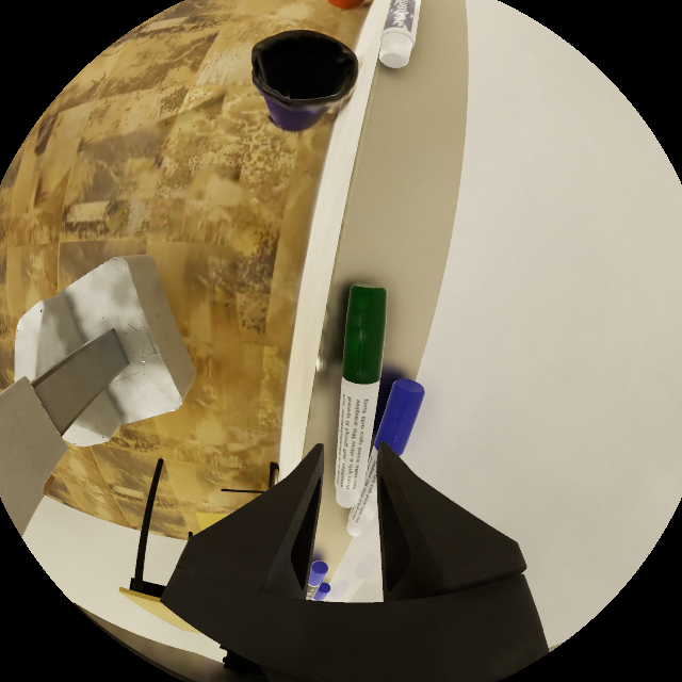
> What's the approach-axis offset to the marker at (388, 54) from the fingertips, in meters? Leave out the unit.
0.022
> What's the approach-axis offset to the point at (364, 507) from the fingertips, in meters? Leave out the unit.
0.018
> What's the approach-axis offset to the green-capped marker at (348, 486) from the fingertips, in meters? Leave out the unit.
0.013
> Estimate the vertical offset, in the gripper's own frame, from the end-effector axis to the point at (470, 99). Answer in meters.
up by 0.185
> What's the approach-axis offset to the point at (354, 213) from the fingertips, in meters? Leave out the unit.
0.030
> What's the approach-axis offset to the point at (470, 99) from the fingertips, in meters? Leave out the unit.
0.047
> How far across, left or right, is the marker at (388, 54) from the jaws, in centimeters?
right by 1.7
